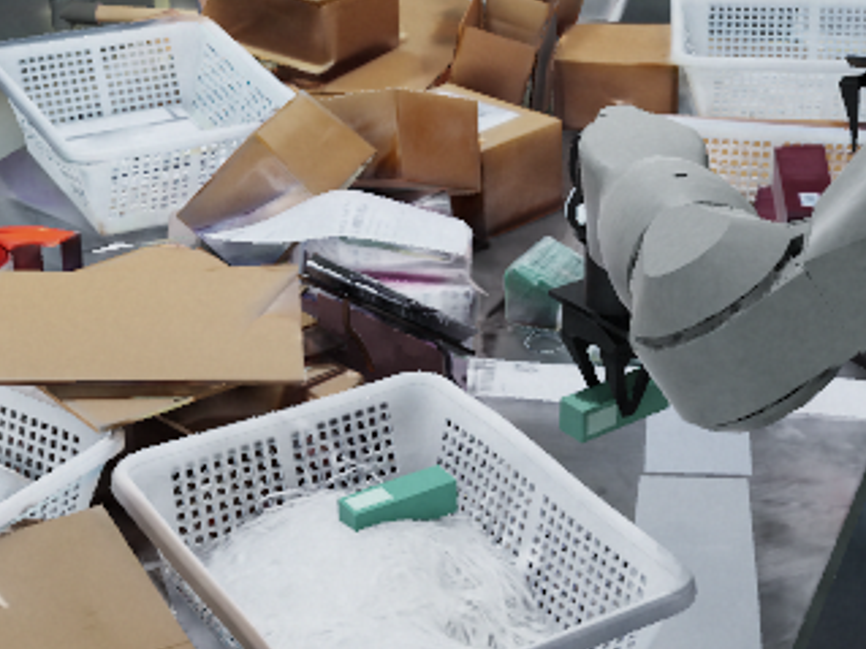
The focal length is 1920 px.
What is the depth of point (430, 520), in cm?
158.9
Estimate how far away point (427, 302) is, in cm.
190.4
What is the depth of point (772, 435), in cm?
179.6
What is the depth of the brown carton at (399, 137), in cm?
214.0
